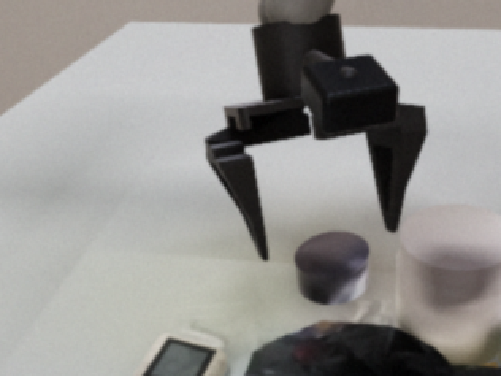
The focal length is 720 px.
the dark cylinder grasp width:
52 millimetres
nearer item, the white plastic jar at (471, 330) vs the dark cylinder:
the white plastic jar
